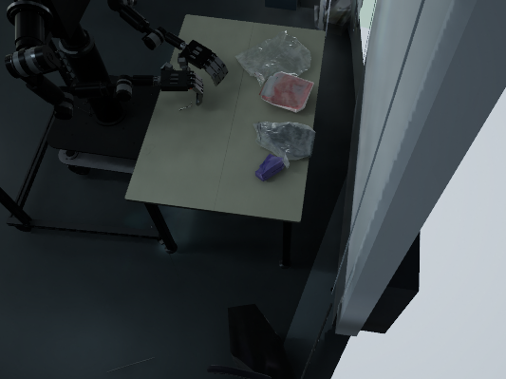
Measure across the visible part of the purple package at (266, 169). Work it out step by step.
Real size: about 13.8 cm
Edge pixels: (258, 178), (279, 157)
Size in the image = sqrt((279 - 258)^2 + (178 - 157)^2) = 30 px
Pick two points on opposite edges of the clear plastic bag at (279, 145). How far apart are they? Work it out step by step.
Real size: about 26.2 cm
Edge pixels: (258, 145), (313, 145)
Size in the image = 313 - 258 = 55 px
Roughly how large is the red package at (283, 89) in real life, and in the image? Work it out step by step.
Real size: about 23.6 cm
Edge pixels: (264, 83), (308, 98)
Size in the image = sqrt((308 - 264)^2 + (98 - 83)^2) = 46 px
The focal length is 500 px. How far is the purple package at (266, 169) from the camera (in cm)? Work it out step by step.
Distance = focal length * real size / size in the image = 500 * 13.8 / 30 = 230.0 cm
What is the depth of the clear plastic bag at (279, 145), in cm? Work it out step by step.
Distance = focal length * real size / size in the image = 500 * 26.2 / 55 = 238.2 cm
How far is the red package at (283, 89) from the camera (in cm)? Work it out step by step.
Distance = focal length * real size / size in the image = 500 * 23.6 / 46 = 256.5 cm
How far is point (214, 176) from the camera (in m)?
2.312
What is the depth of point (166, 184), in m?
2.281
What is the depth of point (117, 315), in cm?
274.5
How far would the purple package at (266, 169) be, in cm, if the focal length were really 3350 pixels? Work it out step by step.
Distance = focal length * real size / size in the image = 3350 * 13.8 / 30 = 1541.0 cm
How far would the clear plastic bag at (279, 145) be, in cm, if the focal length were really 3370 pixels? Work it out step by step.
Distance = focal length * real size / size in the image = 3370 * 26.2 / 55 = 1605.3 cm
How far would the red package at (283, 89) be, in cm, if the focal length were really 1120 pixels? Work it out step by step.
Distance = focal length * real size / size in the image = 1120 * 23.6 / 46 = 574.6 cm
